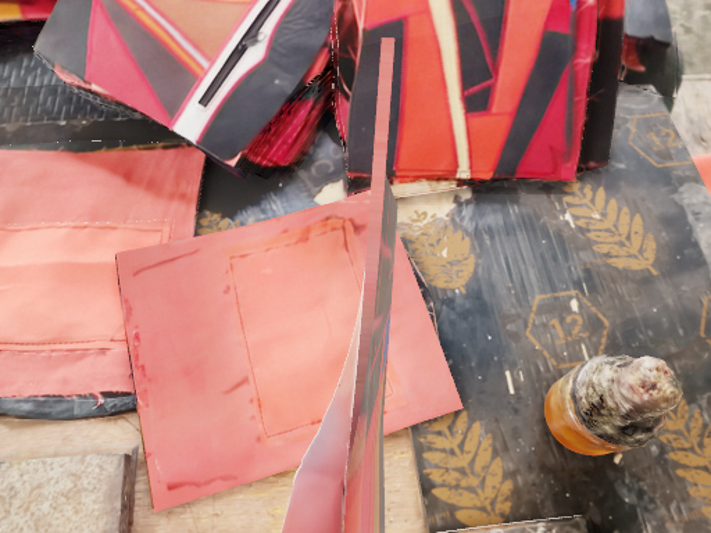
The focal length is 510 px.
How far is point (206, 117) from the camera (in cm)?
47.3
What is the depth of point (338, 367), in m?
0.421
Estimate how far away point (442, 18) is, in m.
0.467
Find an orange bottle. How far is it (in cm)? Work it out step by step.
Position in the image: (600, 404)
Edges: (580, 365), (627, 449)
Size in pixels = sqrt((627 - 580)^2 + (449 - 365)^2) = 96 px
Physical size ≈ 6.6 cm
Depth = focal length * physical size / size in pixels = 510 * 6.6 / 96 = 35.1 cm
